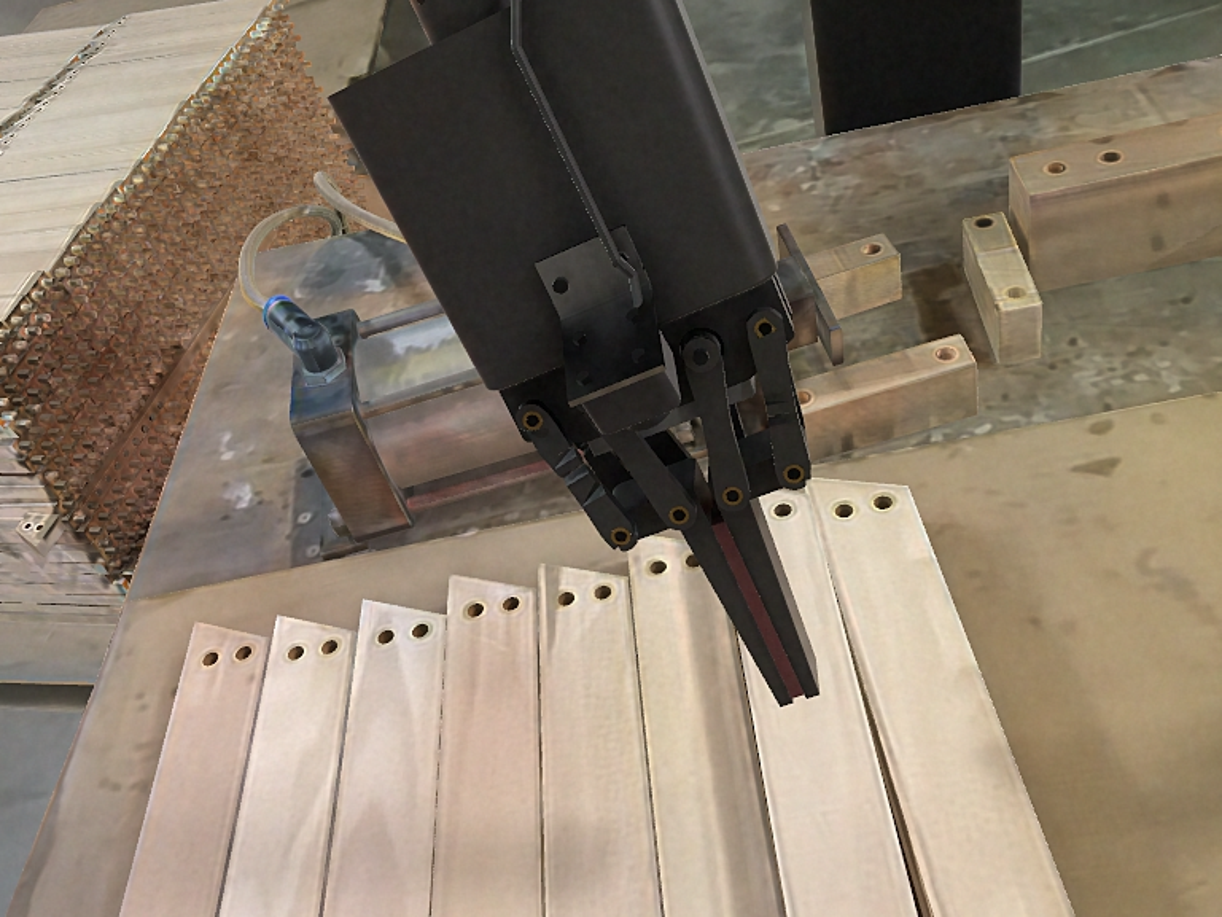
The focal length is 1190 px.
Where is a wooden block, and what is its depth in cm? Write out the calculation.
Position in the image: (928, 370)
Edges: (877, 358), (900, 435)
Apparent size = √((900 − 877)² + (435 − 358)²) = 80 px
Actual size ≈ 4.2 cm
Distance from the camera = focal length × actual size / apparent size = 1190 × 4.2 / 80 = 62.5 cm
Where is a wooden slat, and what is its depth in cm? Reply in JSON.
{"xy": [264, 877], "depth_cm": 48.5}
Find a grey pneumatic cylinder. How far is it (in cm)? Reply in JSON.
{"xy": [385, 384], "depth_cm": 60.4}
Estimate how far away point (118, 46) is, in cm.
177.3
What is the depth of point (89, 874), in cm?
53.0
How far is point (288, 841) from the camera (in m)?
0.495
